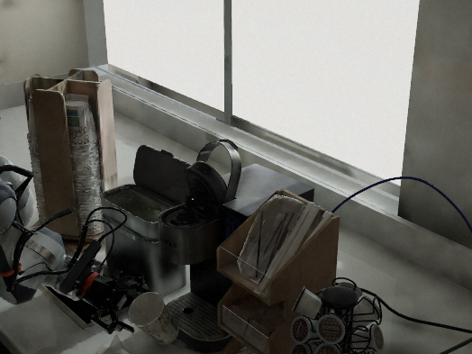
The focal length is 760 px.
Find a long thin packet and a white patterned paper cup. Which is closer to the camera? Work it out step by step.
Long thin packet: pixel (302, 233), depth ≈ 149.2 cm
White patterned paper cup: pixel (152, 312), depth ≈ 175.5 cm
Depths: 149.2 < 175.5
Closer: long thin packet
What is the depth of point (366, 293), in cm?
197.3
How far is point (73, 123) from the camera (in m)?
2.029
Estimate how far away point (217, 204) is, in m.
1.710
